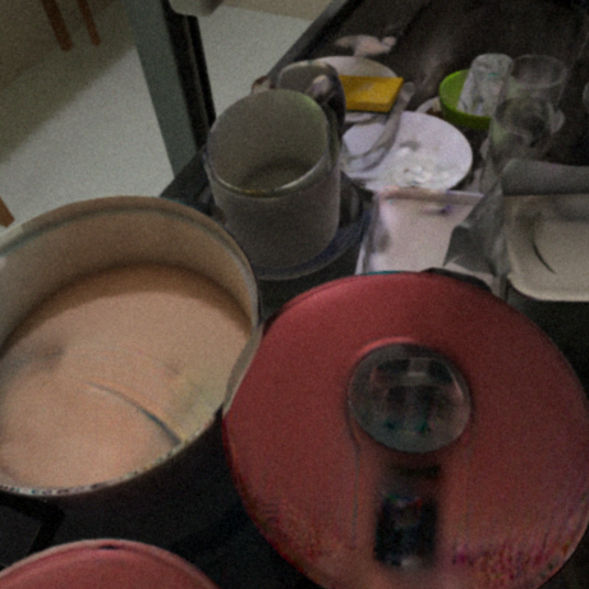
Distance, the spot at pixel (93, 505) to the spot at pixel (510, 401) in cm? 29.8 centimetres
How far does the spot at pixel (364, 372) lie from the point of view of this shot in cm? 33.7 centimetres
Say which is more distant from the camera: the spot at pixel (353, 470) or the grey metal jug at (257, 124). the grey metal jug at (257, 124)
